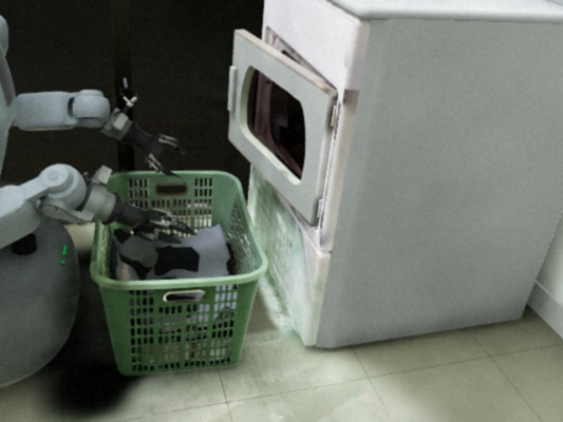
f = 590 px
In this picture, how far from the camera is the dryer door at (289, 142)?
1.56 m

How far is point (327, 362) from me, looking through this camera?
1.60 m

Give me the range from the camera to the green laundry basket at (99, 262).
1.42 m

